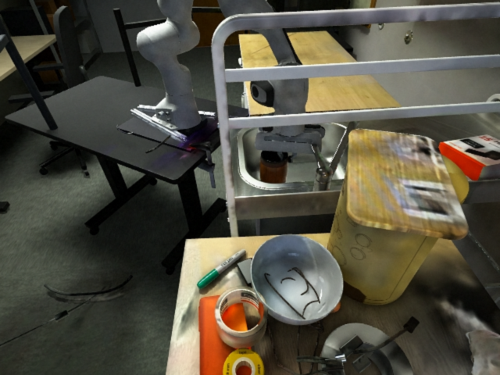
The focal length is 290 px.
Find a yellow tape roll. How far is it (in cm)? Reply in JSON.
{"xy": [251, 360], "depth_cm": 47.4}
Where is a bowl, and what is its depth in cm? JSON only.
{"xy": [290, 255], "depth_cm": 64.9}
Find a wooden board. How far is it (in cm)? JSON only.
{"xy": [387, 194], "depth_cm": 41.6}
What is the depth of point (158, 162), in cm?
113.1
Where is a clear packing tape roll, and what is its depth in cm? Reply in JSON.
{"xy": [231, 335], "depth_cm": 48.1}
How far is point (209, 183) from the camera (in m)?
2.289
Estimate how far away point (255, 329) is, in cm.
48.9
